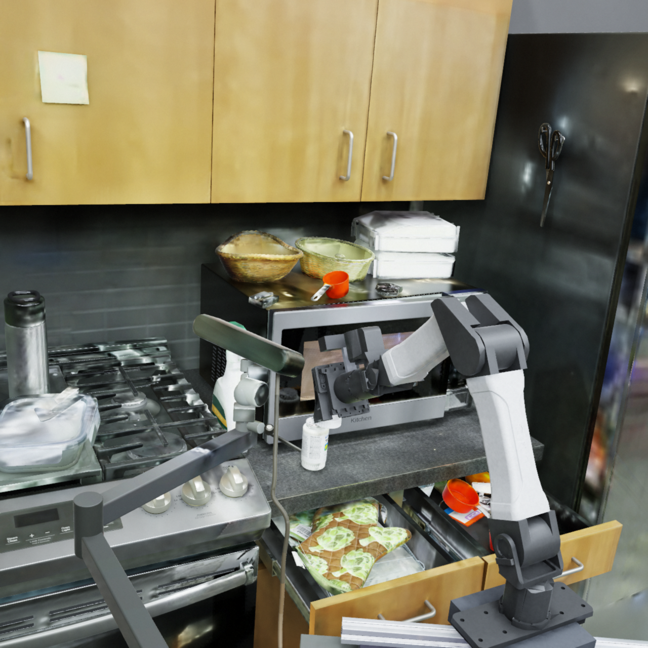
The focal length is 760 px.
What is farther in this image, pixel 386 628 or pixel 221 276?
pixel 221 276

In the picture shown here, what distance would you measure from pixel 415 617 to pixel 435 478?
0.367 metres

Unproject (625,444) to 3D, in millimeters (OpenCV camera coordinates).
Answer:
(620, 248, 1552)

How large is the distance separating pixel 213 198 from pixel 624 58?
0.828m

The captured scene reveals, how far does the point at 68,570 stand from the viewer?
1170 mm

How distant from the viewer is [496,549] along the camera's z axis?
3.331 feet

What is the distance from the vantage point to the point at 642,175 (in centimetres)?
140.2

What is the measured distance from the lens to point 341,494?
149.2 cm

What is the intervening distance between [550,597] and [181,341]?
119.2 centimetres

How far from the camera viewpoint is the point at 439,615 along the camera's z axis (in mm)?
1351

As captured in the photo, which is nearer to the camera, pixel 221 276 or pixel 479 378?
pixel 479 378

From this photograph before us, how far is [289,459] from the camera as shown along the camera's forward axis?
1572 millimetres

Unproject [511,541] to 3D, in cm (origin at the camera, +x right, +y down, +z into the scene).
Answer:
(24.7, 28.6, 99.4)

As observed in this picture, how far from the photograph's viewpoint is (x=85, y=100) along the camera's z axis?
4.384ft

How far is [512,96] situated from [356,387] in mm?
829

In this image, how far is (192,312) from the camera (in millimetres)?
1929

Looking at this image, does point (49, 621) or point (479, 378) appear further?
point (49, 621)

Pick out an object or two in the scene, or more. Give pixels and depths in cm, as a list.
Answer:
- brown basket [264, 253]: 180.3 cm
- stove grate [210, 421]: 150.4 cm
- cabinet door [464, 43]: 165.2 cm
- white box [385, 225]: 179.0 cm
